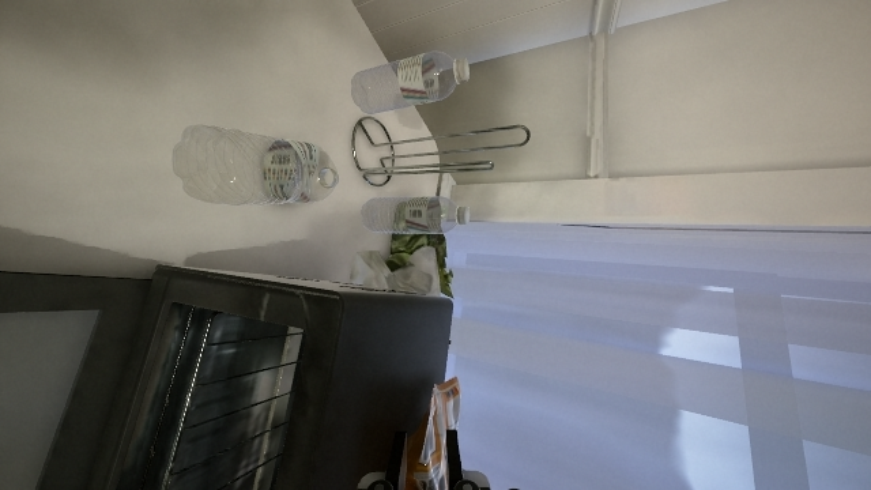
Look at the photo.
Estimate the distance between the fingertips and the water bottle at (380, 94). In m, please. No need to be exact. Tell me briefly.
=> About 0.44 metres straight-line.
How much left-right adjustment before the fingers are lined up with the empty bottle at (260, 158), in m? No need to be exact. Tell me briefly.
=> For the empty bottle at (260, 158): 0.15 metres to the left.
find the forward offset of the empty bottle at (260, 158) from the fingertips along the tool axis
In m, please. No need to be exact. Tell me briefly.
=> Still 0.05 metres.
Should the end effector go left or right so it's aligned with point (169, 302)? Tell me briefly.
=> left
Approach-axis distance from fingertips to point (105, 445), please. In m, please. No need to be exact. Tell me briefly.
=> Approximately 0.03 metres.
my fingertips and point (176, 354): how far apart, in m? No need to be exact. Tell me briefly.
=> About 0.22 metres straight-line.
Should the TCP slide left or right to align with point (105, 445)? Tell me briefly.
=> Left for point (105, 445).
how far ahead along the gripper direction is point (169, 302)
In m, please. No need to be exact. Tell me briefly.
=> Close to 0.03 metres.
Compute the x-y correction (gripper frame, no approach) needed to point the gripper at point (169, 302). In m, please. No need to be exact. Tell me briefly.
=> Move 0.20 metres to the left and 0.08 metres up.
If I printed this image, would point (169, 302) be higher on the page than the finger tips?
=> Yes.
